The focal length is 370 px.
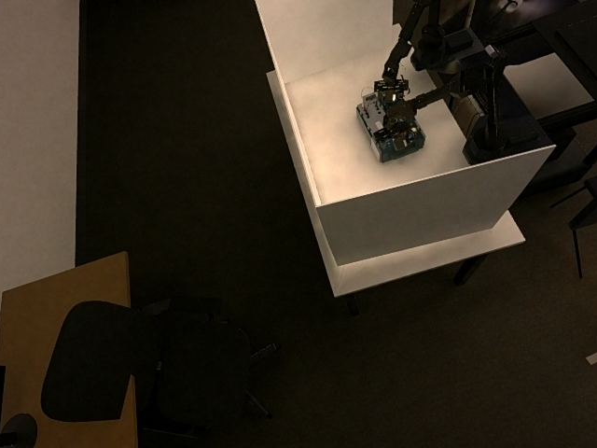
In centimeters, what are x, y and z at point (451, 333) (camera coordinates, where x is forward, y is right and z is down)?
(214.0, 84.9, 61.3)

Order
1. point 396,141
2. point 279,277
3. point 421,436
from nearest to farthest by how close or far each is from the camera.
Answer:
point 396,141 → point 421,436 → point 279,277

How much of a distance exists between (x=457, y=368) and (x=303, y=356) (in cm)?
84.6

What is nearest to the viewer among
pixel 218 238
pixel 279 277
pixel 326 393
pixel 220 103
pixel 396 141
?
pixel 396 141

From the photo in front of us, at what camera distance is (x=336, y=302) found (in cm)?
232.8

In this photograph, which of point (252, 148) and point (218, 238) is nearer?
point (218, 238)

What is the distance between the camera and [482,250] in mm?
1560

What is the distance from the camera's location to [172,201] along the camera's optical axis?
287.9 centimetres

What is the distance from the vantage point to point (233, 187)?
9.242 feet

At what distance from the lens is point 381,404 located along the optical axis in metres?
2.065

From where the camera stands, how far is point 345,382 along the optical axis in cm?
214.2

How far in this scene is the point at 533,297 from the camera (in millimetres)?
2136

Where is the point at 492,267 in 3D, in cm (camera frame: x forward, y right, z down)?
(223.9, 112.2, 25.2)

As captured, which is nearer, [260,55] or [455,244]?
[455,244]

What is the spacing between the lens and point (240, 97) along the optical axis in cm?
316.5

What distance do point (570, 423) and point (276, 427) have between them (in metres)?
1.473

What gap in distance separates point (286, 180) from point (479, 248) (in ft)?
4.928

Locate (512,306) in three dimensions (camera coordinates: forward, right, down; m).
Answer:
(2.137, 1.181, 0.457)

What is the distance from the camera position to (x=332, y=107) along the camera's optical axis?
6.551 feet

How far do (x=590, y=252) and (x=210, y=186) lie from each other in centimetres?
245.0

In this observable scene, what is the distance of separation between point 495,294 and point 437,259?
2.770ft

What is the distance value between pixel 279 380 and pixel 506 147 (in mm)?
1698
